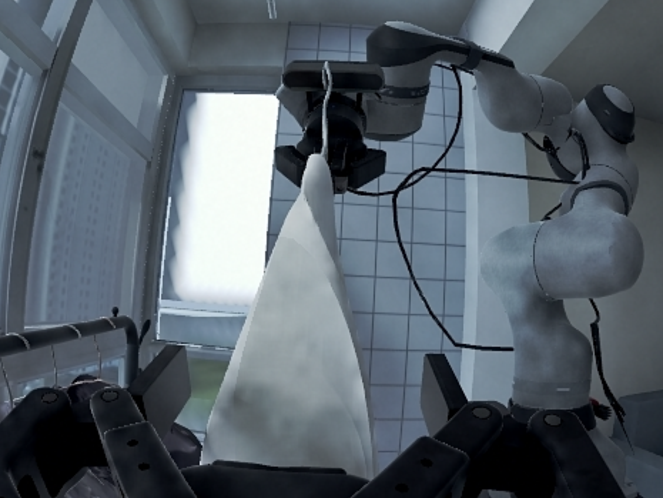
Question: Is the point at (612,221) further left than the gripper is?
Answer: No

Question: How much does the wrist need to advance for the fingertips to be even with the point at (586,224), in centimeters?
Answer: 30.1

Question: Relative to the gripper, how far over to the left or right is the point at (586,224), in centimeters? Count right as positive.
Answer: +30.6

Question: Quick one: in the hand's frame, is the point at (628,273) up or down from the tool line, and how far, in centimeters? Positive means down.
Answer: +3.8

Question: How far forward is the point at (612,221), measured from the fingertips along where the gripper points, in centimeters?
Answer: 27.8

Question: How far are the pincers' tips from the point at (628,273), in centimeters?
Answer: 43.0

